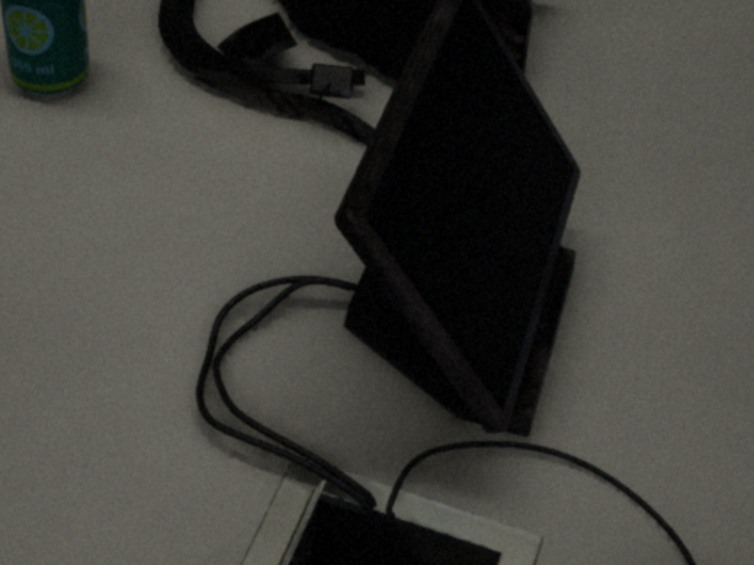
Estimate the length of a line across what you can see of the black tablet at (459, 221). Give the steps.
Real span ≈ 23.7 cm
Edge pixels: (416, 384), (507, 46)
Span in pixels = √((507 − 416)² + (384 − 46)²) = 350 px
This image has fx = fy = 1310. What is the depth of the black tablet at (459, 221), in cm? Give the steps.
Depth = focal length × real span ÷ span in pixels = 1310 × 23.7 ÷ 350 = 88.7 cm
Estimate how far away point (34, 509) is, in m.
0.787
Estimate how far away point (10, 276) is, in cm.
92.4
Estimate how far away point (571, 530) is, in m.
0.789
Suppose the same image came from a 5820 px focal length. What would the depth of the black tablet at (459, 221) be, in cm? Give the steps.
Depth = focal length × real span ÷ span in pixels = 5820 × 23.7 ÷ 350 = 394.1 cm
